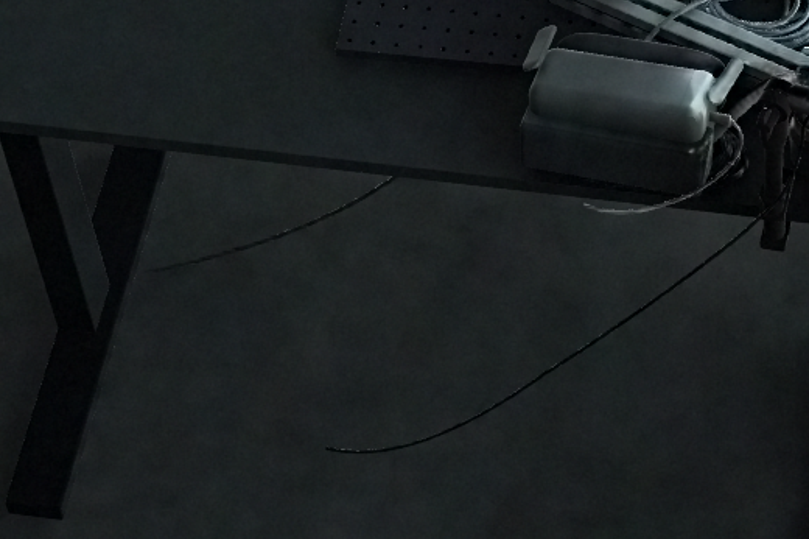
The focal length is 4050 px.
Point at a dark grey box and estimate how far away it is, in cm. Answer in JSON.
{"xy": [607, 95], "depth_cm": 411.0}
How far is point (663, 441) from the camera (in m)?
4.98
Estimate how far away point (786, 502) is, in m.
4.91
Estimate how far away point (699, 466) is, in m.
4.95
